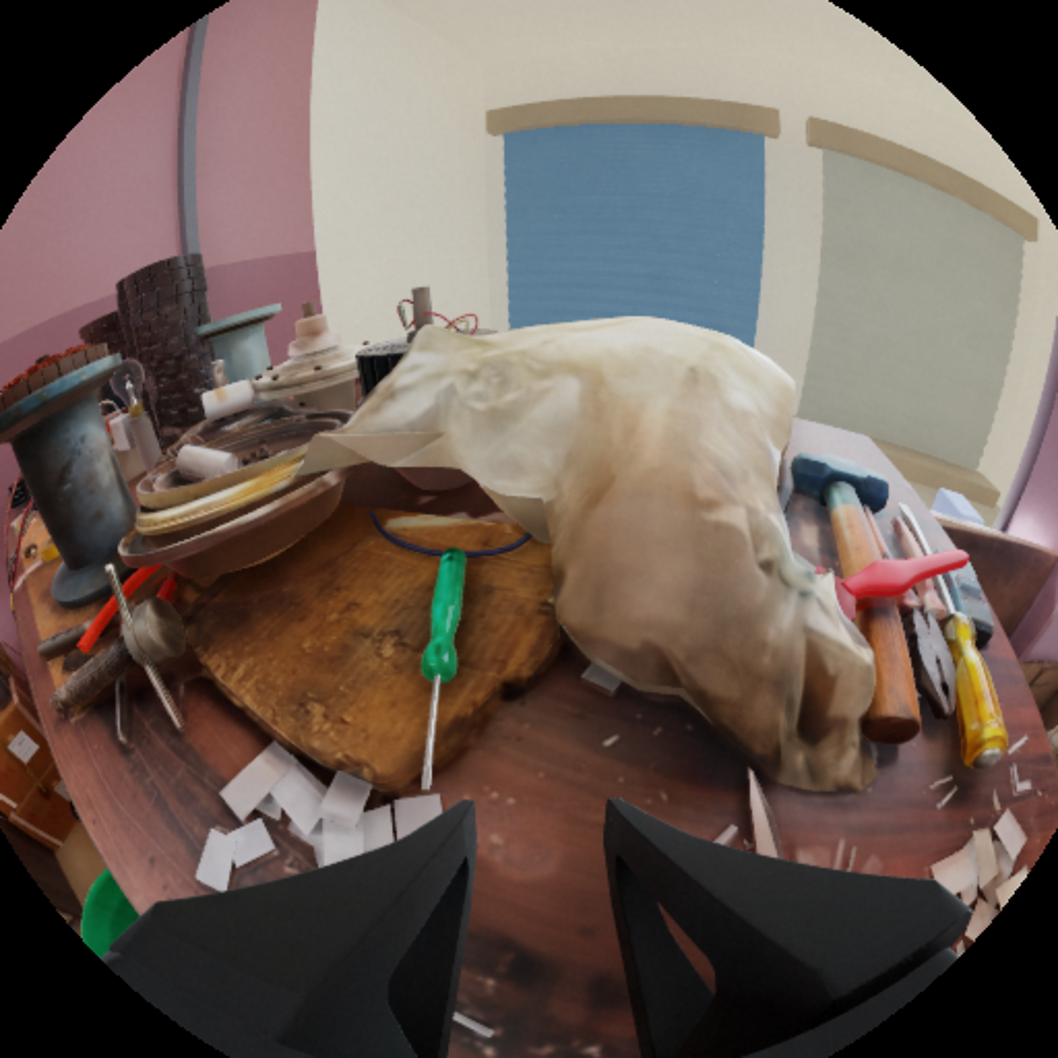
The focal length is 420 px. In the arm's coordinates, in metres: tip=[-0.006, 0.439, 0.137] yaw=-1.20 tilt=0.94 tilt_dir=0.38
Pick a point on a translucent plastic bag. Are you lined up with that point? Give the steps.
Translucent plastic bag: at (649, 511)
Where the gripper would land if lowered straight down: (540, 863)
Gap right in the picture ≈ 0.047 m
Gap up in the picture ≈ 0.113 m
Picture right, in the arm's axes = (cos(yaw), sin(yaw)) = (cos(-1.20), sin(-1.20)) = (0.362, -0.932)
Picture up, in the arm's axes = (-sin(yaw), cos(yaw)) = (0.932, 0.362)
Move = gap right * picture right + gap up * picture up = 0.047 * (0.362, -0.932) + 0.113 * (0.932, 0.362) = (0.122, -0.003) m
Target = tip + move = (-0.006, 0.439) + (0.122, -0.003) = (0.116, 0.436) m
Length of the move = sqrt(0.122^2 + (-0.003)^2) = 0.122 m
Lined up (within 0.02 m)? 0.122 >= 0.02, so no
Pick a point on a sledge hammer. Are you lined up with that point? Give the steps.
Sledge hammer: at (850, 482)
Where the gripper would land if lowered straight down: (540, 863)
Gap right in the picture ≈ 0.273 m
Gap up in the picture ≈ 0.228 m
Picture right, in the arm's axes = (cos(yaw), sin(yaw)) = (cos(-1.20), sin(-1.20)) = (0.362, -0.932)
Picture up, in the arm's axes = (-sin(yaw), cos(yaw)) = (0.932, 0.362)
Move = gap right * picture right + gap up * picture up = 0.273 * (0.362, -0.932) + 0.228 * (0.932, 0.362) = (0.311, -0.172) m
Target = tip + move = (-0.006, 0.439) + (0.311, -0.172) = (0.305, 0.267) m
Length of the move = sqrt(0.311^2 + (-0.172)^2) = 0.355 m
Lined up (within 0.02 m)? 0.355 >= 0.02, so no
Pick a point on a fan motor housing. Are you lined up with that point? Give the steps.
Fan motor housing: at (257, 515)
Where the gripper would land if lowered straight down: (540, 863)
Gap right in the picture ≈ -0.135 m
Gap up in the picture ≈ 0.120 m
Picture right, in the arm's axes = (cos(yaw), sin(yaw)) = (cos(-1.20), sin(-1.20)) = (0.362, -0.932)
Picture up, in the arm's axes = (-sin(yaw), cos(yaw)) = (0.932, 0.362)
Move = gap right * picture right + gap up * picture up = -0.135 * (0.362, -0.932) + 0.120 * (0.932, 0.362) = (0.063, 0.169) m
Target = tip + move = (-0.006, 0.439) + (0.063, 0.169) = (0.057, 0.608) m
Length of the move = sqrt(0.063^2 + 0.169^2) = 0.180 m
Lined up (within 0.02 m)? 0.180 >= 0.02, so no
